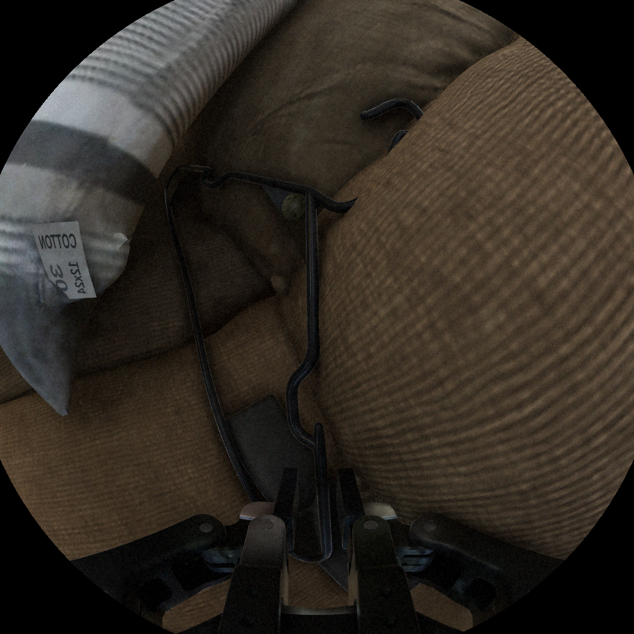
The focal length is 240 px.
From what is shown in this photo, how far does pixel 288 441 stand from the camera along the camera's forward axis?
0.488 feet

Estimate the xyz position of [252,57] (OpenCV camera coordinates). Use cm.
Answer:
(-6.1, -24.5, 12.3)

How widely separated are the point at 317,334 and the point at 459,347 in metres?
0.070

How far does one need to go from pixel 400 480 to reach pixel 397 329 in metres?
0.056

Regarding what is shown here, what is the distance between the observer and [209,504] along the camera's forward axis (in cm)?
11.3

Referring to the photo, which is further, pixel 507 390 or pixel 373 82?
pixel 373 82

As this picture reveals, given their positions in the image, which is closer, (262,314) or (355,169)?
(355,169)

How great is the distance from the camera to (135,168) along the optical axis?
91 millimetres

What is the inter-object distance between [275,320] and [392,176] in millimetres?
155

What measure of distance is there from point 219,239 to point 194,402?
157mm

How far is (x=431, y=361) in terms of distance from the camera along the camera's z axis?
0.198ft

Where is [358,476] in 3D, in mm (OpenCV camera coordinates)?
(21, 81, 102)

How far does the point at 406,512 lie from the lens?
2.68 inches

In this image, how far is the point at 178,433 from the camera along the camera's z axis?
13.6 centimetres

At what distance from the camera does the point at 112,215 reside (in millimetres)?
92

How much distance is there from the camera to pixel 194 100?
0.096m

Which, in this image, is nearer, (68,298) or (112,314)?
(68,298)
